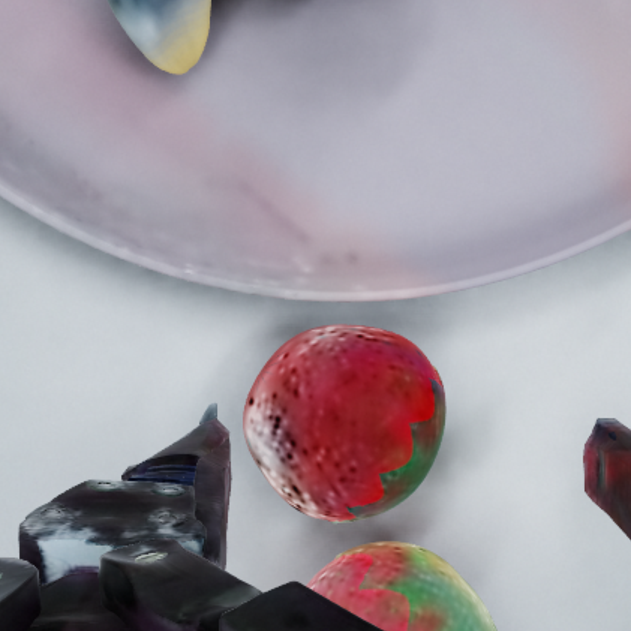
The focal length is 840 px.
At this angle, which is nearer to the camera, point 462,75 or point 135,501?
point 135,501

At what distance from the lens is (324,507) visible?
18.7 cm

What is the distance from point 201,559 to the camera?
99mm

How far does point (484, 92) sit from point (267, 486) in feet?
0.366

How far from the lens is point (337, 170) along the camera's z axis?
203 millimetres

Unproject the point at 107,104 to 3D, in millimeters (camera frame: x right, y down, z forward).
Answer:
(-48, -48, 196)

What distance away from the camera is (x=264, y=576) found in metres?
0.224

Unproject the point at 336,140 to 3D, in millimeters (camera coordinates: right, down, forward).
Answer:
(5, -41, 202)

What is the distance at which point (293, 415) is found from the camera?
0.607 ft

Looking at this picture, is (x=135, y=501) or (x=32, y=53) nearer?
(x=135, y=501)

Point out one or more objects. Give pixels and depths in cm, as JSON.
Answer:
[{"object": "red strawberry", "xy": [328, 387], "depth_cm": 18.1}]

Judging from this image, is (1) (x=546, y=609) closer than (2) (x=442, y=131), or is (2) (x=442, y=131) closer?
(2) (x=442, y=131)

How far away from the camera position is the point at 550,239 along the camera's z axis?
0.201 meters

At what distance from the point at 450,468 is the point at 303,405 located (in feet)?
0.193

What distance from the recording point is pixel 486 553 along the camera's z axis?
0.227 m

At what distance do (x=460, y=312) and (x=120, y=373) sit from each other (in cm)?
8.8

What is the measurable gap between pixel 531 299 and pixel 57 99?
124 mm

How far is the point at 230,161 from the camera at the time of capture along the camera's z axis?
0.200 m
